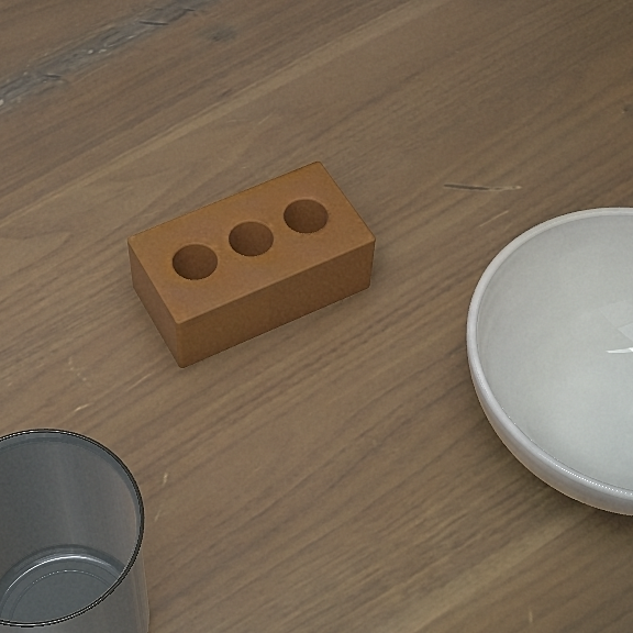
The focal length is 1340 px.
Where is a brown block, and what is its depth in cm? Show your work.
Pixel: (243, 280)
Opposite edges: (144, 307), (359, 214)
Size in pixels = √((359 - 144)² + (307 - 214)²) = 234 px
Physical size ≈ 10.8 cm
Depth = focal length · physical size / size in pixels = 1340 · 10.8 / 234 = 61.8 cm
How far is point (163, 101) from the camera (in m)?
0.714
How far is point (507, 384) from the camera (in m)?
0.582
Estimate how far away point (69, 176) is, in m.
0.686
